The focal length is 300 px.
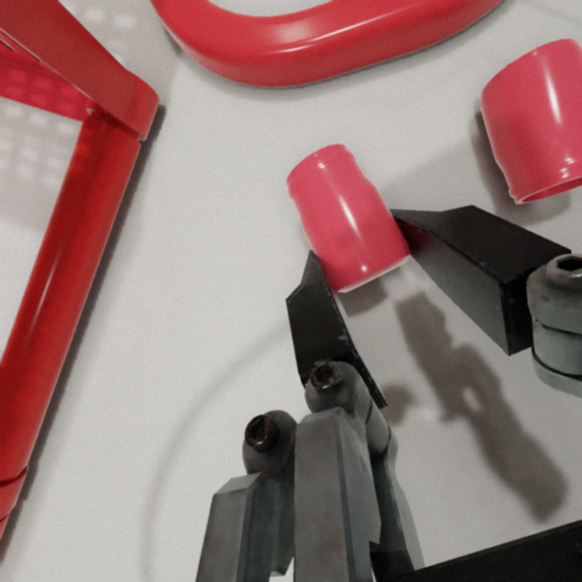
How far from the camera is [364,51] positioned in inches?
4.45

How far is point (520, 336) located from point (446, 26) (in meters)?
0.119

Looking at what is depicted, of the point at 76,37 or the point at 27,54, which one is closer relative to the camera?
the point at 76,37

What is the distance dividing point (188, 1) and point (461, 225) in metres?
0.139

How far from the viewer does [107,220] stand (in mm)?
135

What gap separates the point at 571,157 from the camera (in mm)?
86

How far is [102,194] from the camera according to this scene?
5.08 inches

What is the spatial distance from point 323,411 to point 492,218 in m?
0.054

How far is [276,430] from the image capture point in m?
0.046

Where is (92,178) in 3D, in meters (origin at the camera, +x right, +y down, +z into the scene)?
(-0.084, -0.048, 0.125)

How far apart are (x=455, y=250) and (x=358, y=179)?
0.040 metres

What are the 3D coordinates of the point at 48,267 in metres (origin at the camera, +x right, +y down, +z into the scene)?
(-0.103, -0.010, 0.126)

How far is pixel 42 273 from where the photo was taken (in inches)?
4.98

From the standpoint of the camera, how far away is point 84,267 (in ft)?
0.437

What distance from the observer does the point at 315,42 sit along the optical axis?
0.357 ft

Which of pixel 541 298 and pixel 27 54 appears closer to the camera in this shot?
pixel 541 298

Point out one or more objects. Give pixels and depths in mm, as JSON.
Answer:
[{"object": "red foot cap", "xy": [340, 223], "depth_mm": 86}, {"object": "red plastic rack", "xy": [114, 114], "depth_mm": 120}]

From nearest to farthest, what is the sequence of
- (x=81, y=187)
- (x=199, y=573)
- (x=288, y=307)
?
(x=199, y=573) < (x=288, y=307) < (x=81, y=187)
